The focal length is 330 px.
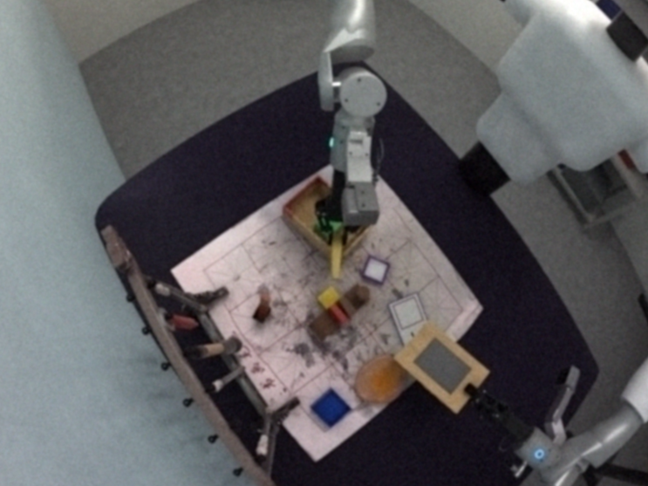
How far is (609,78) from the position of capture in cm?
29.5

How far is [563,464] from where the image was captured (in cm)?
33.1

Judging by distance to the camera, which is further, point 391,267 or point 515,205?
point 515,205

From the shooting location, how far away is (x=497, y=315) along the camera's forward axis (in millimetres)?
687

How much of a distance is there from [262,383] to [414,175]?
0.581m

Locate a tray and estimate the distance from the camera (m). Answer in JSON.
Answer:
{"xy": [336, 406], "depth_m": 0.583}

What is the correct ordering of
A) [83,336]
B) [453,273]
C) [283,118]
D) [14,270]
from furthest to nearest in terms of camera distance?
[283,118]
[453,273]
[83,336]
[14,270]

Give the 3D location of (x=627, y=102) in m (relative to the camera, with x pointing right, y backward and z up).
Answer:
(0.430, -0.289, 0.207)

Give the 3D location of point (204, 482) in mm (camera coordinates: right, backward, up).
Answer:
(-175, -355, -341)

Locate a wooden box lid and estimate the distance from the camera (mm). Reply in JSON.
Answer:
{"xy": [426, 346], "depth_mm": 514}

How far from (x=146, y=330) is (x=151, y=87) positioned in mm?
1885

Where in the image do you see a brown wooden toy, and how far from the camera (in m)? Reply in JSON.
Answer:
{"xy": [352, 295], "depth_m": 0.643}

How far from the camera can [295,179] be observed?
719 millimetres

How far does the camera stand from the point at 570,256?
163.9 centimetres

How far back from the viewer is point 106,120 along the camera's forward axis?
1520 mm

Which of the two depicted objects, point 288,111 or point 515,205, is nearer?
point 288,111

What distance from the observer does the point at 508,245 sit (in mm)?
743

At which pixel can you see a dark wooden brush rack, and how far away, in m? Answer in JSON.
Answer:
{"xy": [264, 480], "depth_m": 0.249}

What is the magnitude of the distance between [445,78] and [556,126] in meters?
1.770

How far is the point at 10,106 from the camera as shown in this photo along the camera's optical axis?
1.316 feet

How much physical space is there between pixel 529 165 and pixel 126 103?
199.9cm
